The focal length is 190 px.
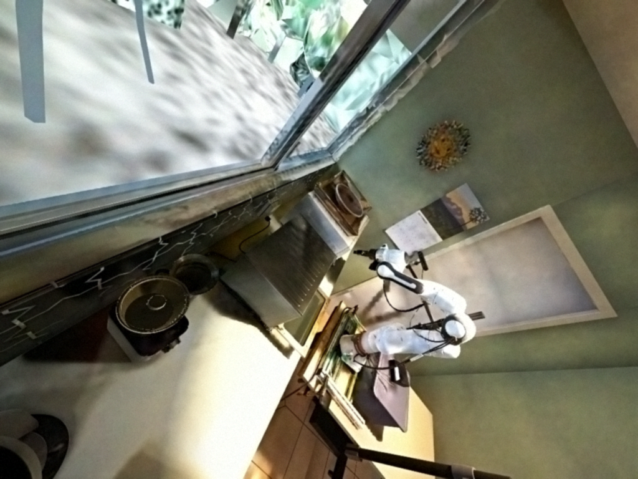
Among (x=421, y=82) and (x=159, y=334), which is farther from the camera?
(x=421, y=82)

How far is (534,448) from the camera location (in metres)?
1.35

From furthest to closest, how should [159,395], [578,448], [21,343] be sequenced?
[578,448] > [159,395] > [21,343]

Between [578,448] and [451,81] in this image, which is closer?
[451,81]

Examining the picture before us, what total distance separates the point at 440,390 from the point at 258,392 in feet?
7.33

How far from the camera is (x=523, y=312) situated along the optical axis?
4.850ft

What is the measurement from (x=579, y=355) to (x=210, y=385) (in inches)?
99.52

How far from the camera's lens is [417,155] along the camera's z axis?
1260mm

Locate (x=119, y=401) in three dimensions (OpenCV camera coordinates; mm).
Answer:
(-507, 414, 482)

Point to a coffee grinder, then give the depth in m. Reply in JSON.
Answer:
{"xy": [143, 328], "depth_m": 0.388}

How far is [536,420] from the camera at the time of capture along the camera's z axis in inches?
56.53

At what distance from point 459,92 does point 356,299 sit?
184.1 centimetres

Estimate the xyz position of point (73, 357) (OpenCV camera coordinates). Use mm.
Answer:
(-605, 291, 467)

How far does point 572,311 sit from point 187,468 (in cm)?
231.9

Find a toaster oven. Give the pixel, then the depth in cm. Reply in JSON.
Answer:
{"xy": [302, 261], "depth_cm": 81.0}

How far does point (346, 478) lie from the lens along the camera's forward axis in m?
1.64

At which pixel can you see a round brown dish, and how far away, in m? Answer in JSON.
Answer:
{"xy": [346, 197], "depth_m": 1.281}

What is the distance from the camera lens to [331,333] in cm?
126.6

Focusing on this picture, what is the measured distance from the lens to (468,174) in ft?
3.97

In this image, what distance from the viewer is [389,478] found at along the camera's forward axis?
103.9cm
